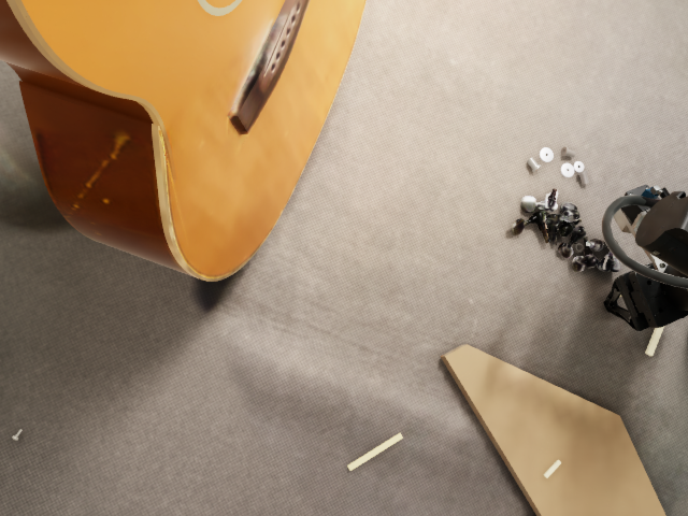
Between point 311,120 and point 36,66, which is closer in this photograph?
point 36,66

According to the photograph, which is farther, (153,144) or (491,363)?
(491,363)

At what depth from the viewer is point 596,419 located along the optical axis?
776mm

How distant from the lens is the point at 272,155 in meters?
0.626

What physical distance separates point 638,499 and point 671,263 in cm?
30.0

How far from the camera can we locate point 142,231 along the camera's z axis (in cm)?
49.5

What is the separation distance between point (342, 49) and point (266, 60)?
0.719ft

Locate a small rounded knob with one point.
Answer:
(528, 206)

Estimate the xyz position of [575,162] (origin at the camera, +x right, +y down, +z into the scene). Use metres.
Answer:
(0.284, -0.117, 0.836)

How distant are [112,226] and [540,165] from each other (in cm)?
51.7

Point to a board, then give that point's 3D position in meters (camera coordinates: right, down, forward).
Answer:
(589, 482), at (0.275, 0.251, 0.763)

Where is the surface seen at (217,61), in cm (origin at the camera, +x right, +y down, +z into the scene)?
(-8.5, -13.2, 46.4)

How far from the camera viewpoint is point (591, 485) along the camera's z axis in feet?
2.503

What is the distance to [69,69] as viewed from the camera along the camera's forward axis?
12.79 inches

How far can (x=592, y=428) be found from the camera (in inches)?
30.45

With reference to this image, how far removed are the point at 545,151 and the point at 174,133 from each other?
528 millimetres

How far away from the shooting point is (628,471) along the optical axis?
775 mm

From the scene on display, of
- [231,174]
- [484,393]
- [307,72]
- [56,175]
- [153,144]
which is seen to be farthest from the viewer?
[484,393]

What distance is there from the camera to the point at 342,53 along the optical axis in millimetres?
728
